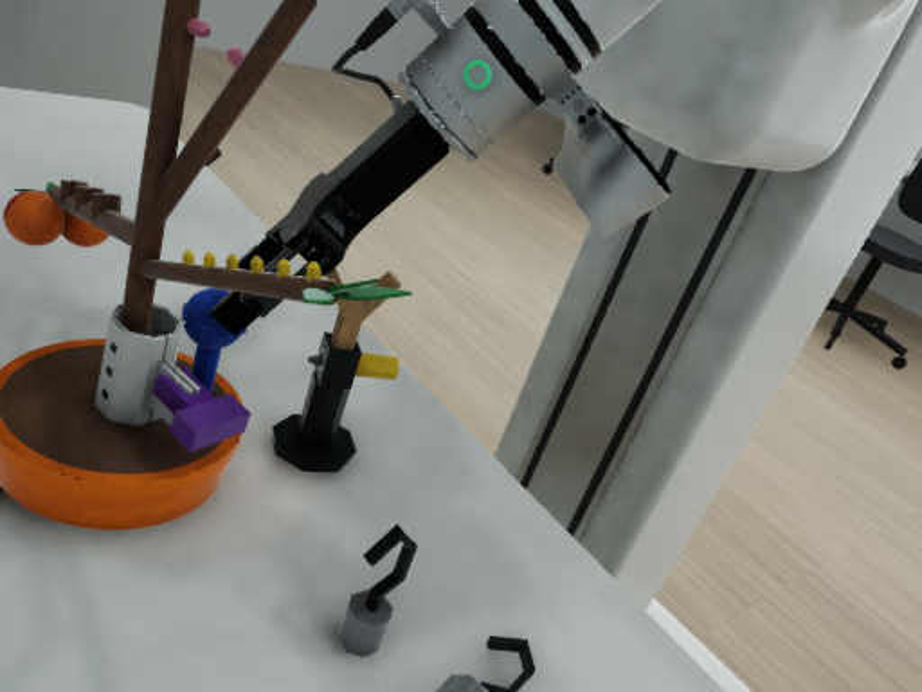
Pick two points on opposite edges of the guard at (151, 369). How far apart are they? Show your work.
Real span ≈ 6.4 cm
Endpoints: (142, 425), (163, 306)
Apparent span = sqrt((163 - 142)^2 + (425 - 306)^2) = 121 px
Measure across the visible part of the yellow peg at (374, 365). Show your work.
Real span ≈ 2.6 cm
Endpoints: (358, 364), (399, 368)
Apparent span = sqrt((399 - 358)^2 + (368 - 364)^2) = 41 px
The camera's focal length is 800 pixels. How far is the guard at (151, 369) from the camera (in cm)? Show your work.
Distance from the camera = focal length * real span / apparent span = 800 * 6.4 / 121 = 42.3 cm
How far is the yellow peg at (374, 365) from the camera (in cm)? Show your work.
Distance from the camera = focal length * real span / apparent span = 800 * 2.6 / 41 = 50.7 cm
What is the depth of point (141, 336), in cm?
39.7
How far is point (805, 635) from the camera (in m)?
1.714
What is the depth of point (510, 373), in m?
2.320
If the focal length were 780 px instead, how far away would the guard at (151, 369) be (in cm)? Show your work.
Distance from the camera = focal length * real span / apparent span = 780 * 6.4 / 121 = 41.3 cm
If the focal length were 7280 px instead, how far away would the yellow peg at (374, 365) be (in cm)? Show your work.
Distance from the camera = focal length * real span / apparent span = 7280 * 2.6 / 41 = 461.7 cm
